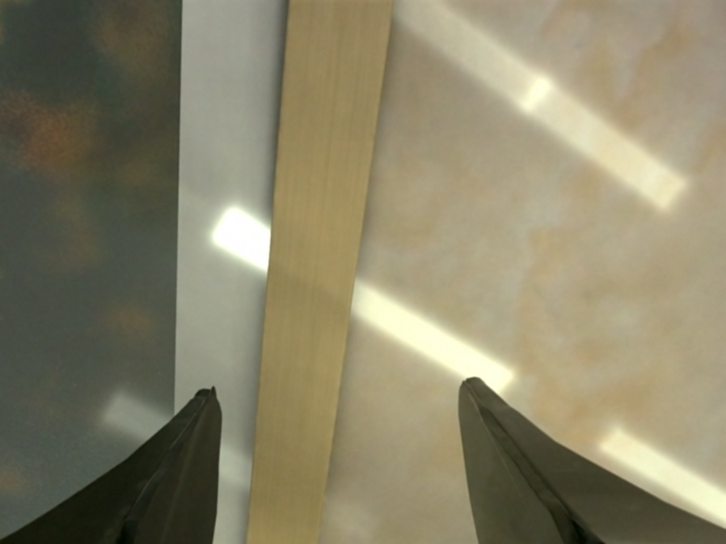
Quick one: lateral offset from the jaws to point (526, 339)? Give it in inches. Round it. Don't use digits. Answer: Two inches to the right.
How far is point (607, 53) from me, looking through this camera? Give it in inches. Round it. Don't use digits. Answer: Seven inches.
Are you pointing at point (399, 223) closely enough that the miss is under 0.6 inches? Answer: No.
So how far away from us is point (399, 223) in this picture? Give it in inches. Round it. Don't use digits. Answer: Eight inches.
